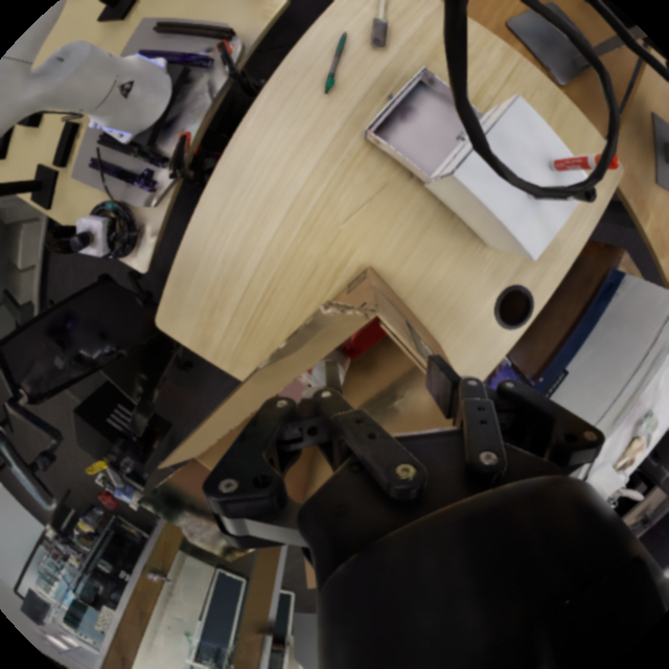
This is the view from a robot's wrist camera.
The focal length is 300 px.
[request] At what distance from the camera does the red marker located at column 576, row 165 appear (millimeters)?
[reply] approximately 219 mm
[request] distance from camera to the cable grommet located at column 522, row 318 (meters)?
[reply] approximately 0.528 m
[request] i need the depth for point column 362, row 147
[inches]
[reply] approximately 16.9 in
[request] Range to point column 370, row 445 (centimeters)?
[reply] approximately 8.4 cm
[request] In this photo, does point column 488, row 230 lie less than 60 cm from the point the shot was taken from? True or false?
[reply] true
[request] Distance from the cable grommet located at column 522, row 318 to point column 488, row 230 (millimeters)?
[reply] approximately 242 mm
